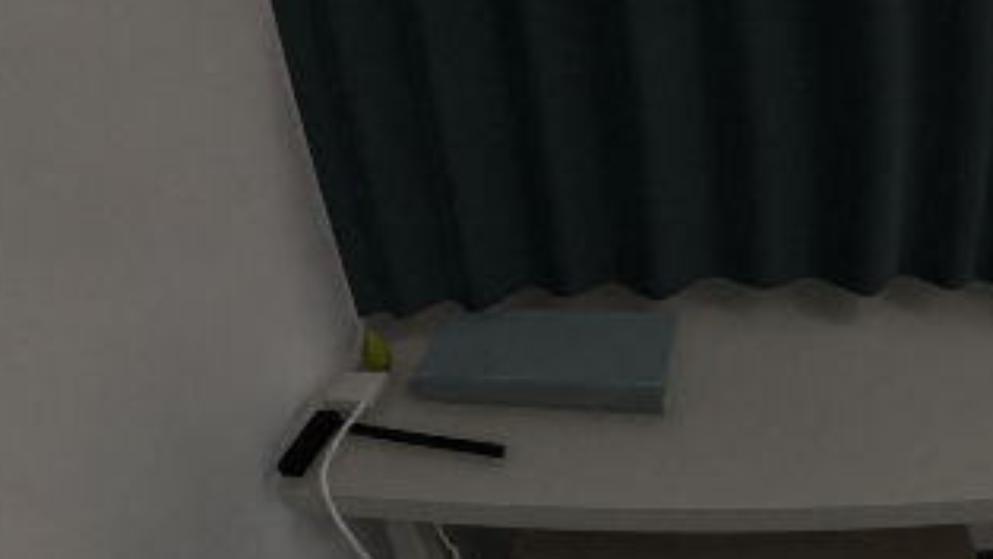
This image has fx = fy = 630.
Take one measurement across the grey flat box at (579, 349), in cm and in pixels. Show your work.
Physical size ≈ 20.4 cm
Edges: (430, 344), (672, 353)
Size in pixels = √((672 − 430)² + (353 − 344)²) = 242 px
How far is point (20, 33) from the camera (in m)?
0.229
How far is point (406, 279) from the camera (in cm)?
56.8
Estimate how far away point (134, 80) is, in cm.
31.7
